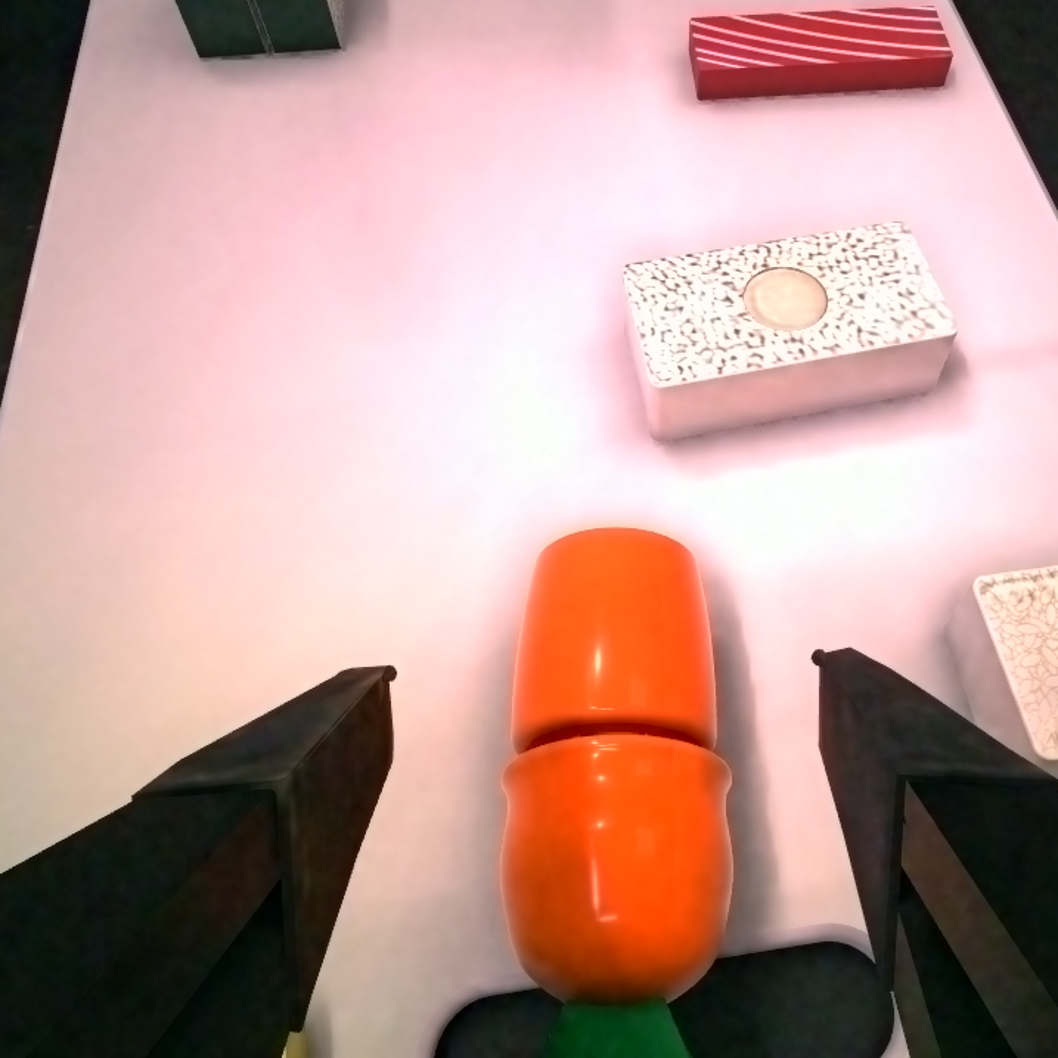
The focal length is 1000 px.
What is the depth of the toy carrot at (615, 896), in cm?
15.7
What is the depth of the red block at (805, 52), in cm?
29.5
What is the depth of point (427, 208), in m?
0.273
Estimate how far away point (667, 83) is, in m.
0.301
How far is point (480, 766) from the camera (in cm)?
19.5
